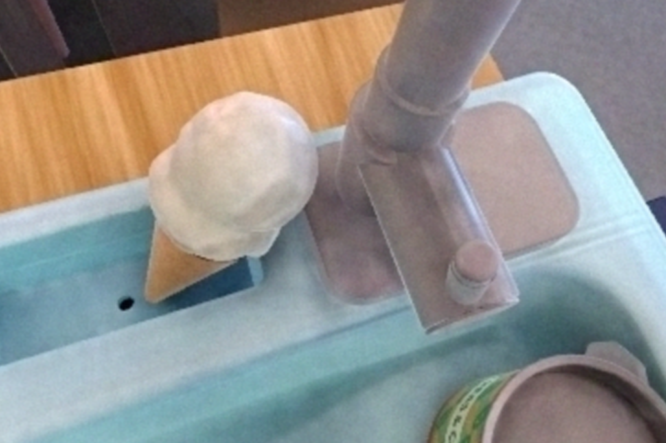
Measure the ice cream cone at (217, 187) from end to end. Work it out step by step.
Physical size ≈ 4.6 cm
Edge pixels: (154, 215), (314, 145)
Size in pixels = √((314 − 154)² + (215 − 145)²) = 175 px
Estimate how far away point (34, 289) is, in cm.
20.4
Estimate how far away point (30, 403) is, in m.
0.156
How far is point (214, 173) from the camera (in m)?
0.137
